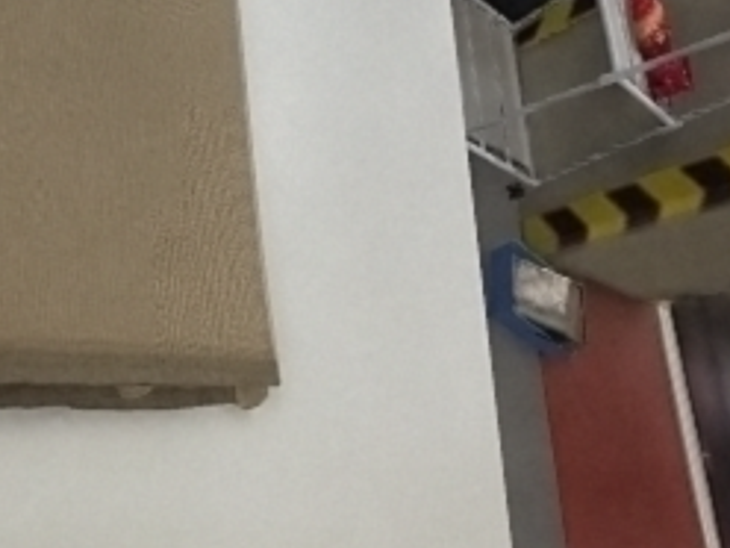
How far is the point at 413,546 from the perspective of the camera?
13.48 inches

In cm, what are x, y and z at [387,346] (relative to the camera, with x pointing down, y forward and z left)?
(3.3, 36.5, -0.9)

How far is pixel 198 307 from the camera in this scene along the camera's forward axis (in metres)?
0.272

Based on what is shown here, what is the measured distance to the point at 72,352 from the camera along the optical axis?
0.751 ft

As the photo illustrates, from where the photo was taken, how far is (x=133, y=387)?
251 mm

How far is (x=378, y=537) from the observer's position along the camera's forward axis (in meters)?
0.328

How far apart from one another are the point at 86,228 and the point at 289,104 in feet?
0.468

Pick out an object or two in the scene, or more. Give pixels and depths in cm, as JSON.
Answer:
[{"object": "blue bin", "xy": [498, 266], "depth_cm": 205.8}, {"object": "red bag", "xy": [649, 42], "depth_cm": 188.7}, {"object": "container", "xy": [566, 331], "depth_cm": 207.4}]

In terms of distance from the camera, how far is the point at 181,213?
0.906 ft

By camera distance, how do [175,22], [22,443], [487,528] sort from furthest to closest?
1. [487,528]
2. [175,22]
3. [22,443]

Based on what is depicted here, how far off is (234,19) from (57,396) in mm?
182

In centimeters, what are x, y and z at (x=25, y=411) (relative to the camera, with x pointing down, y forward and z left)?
(4.1, 22.6, 10.2)

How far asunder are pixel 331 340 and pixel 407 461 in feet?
0.213

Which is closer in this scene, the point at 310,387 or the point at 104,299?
the point at 104,299

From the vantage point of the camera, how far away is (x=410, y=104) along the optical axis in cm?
43.7

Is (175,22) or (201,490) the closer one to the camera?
(201,490)

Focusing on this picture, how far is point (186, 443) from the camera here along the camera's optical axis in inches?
10.55
